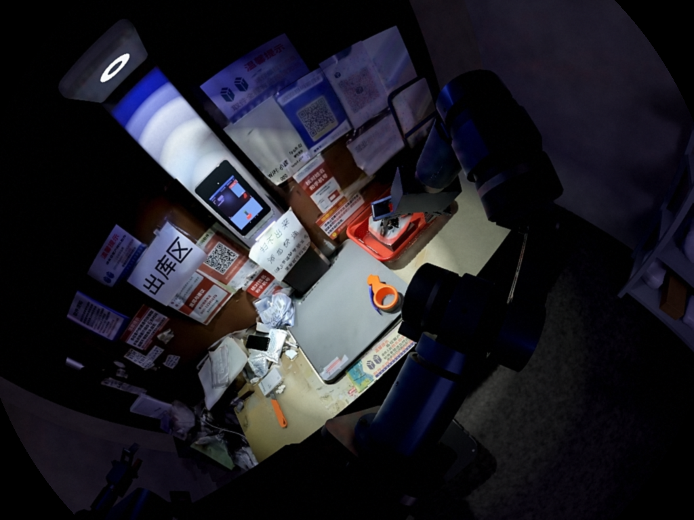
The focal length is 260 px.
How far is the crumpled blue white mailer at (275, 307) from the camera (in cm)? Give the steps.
Real size ≈ 14.9 cm
Opposite edges: (271, 297), (283, 327)
Apparent size = sqrt((283 - 271)^2 + (327 - 297)^2) = 32 px
Distance = focal length * real size / apparent size = 260 * 14.9 / 32 = 121.1 cm
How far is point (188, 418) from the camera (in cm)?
104.6
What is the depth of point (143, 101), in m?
0.448
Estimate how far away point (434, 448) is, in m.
0.274
